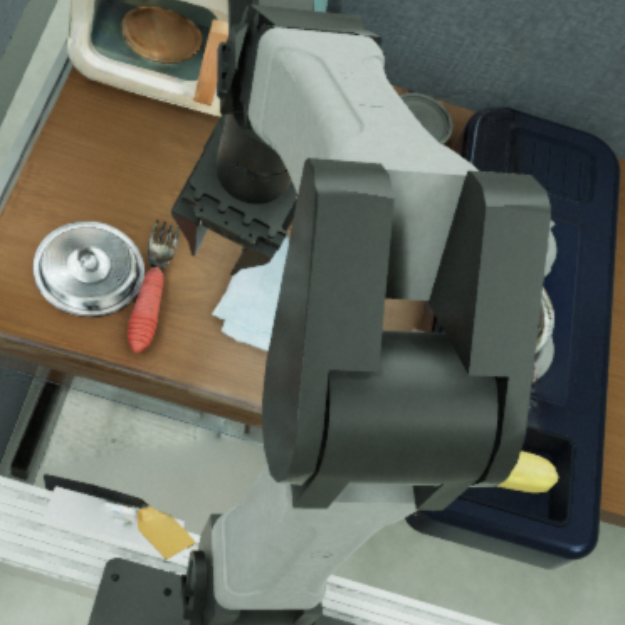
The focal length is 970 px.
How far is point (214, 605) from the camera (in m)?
0.577
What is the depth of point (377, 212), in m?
0.346
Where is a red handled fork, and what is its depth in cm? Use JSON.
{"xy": [150, 286], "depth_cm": 83.3}
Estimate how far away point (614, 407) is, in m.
0.884
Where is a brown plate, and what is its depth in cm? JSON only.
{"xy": [157, 24], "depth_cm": 94.1}
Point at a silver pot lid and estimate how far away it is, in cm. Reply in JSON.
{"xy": [78, 256], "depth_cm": 85.0}
